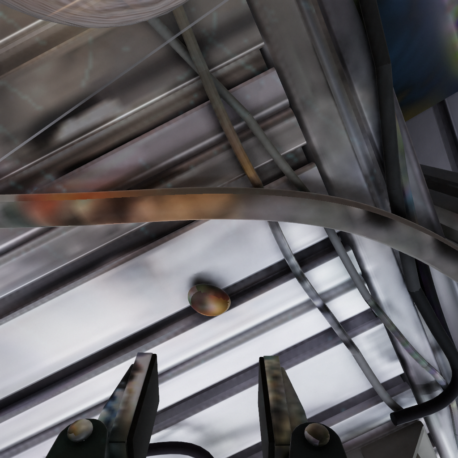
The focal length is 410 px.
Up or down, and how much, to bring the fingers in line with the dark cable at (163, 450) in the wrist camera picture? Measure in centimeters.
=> 5.9 down
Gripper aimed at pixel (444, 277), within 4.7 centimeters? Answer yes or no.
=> No
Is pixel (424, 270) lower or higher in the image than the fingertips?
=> Higher
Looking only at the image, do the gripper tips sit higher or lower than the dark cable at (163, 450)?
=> Higher
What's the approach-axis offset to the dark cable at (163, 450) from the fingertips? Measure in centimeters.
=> 2.3
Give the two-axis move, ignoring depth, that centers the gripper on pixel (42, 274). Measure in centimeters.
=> 6.9 to the left, then 2.2 up
